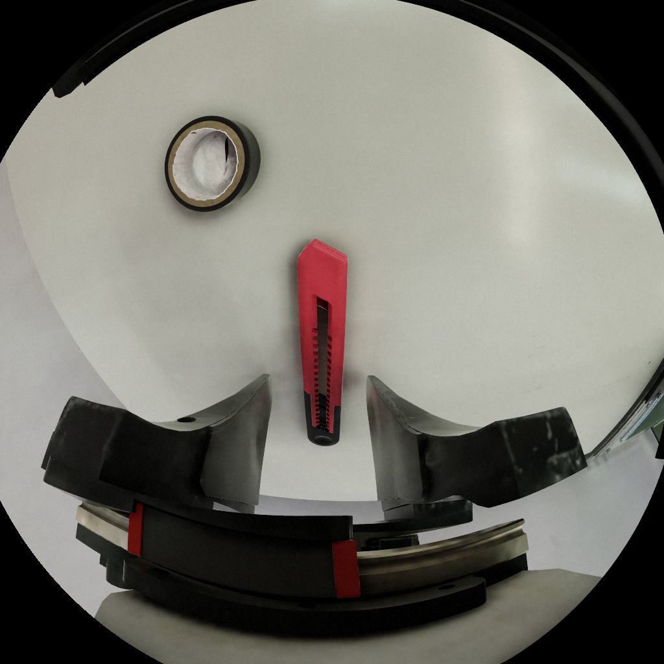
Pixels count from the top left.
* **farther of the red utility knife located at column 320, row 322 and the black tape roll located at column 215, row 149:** red utility knife
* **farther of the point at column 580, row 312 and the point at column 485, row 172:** point at column 580, row 312
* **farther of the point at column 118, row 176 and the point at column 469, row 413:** point at column 469, row 413
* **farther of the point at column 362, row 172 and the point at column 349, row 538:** point at column 362, row 172
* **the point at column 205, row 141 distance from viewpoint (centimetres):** 7.9
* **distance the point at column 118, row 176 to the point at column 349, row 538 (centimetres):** 17.5
